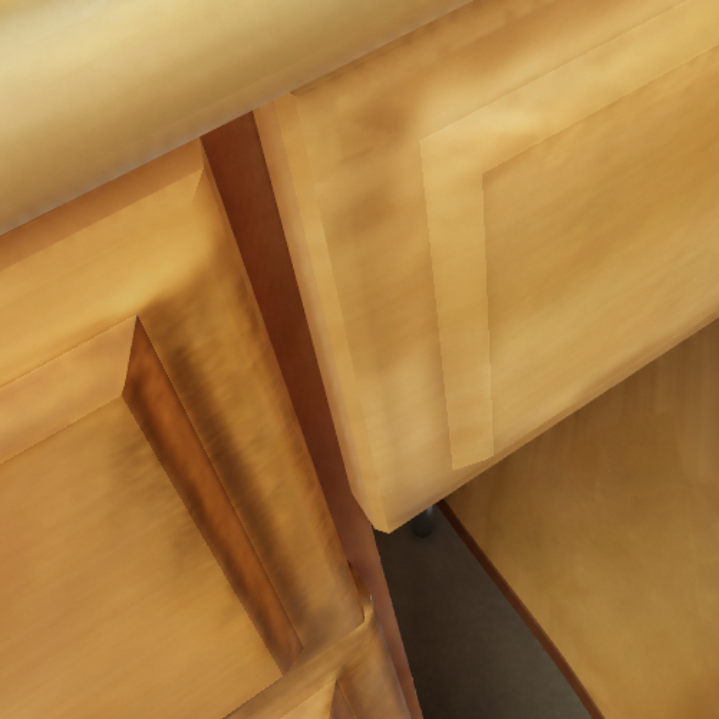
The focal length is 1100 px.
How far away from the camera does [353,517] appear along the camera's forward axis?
0.800 ft

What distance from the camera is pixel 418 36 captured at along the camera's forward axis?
121 millimetres

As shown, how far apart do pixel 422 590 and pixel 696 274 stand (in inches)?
25.64

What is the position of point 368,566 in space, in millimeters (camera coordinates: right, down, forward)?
(2, 48, 266)

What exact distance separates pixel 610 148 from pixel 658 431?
1.011ft

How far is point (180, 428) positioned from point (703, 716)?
11.45 inches

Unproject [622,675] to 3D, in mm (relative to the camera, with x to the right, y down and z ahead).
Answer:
(90, 106, 386)

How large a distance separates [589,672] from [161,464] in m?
0.28

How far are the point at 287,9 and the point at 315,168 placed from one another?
1.54 inches

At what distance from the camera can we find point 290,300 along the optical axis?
0.18m

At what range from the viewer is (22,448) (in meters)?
0.13

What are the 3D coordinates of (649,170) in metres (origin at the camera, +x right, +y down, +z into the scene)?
(0.042, -0.027, 0.156)

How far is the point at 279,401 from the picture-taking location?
160mm

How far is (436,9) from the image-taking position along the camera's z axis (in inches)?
3.95

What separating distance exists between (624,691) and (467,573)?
43.7 cm

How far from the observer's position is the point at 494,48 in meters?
0.13

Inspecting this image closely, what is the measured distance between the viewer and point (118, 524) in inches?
5.80

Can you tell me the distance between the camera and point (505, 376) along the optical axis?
0.579 feet
